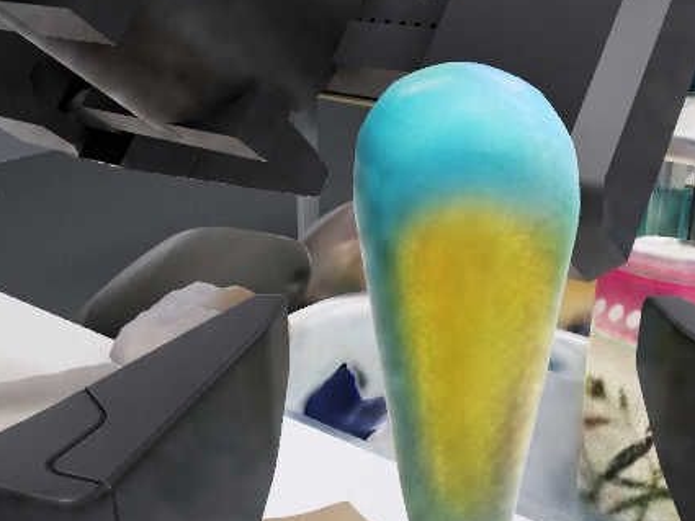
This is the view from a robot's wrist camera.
I want to know how far the spot at pixel (564,275) is from the camera. Report lengths in m. Return JSON.

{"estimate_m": 0.105}

What distance separates the spot at pixel (8,89) from the camera, in m? Return JSON.

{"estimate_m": 0.232}

Estimate how far from the lens the spot at pixel (210,312) is. Report lengths in m. Return JSON.

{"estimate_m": 0.794}

Roughly how far is the spot at pixel (8,89) from the spot at pixel (210,312) in the actual scene, in m? Return JSON.

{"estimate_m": 0.570}

